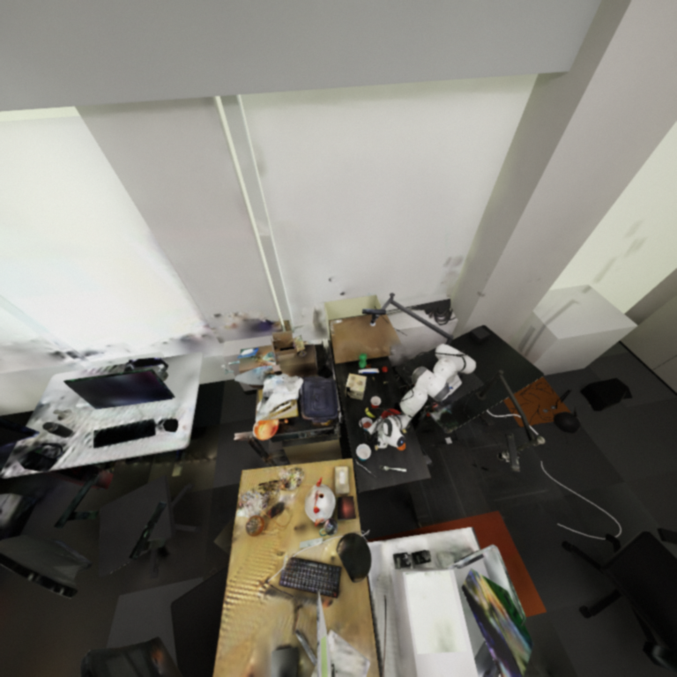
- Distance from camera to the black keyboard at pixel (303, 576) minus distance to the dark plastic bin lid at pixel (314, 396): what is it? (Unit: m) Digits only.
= -0.58
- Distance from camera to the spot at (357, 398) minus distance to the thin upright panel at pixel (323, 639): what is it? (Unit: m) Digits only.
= 1.12
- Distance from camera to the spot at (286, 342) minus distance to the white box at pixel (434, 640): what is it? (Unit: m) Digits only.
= 1.05
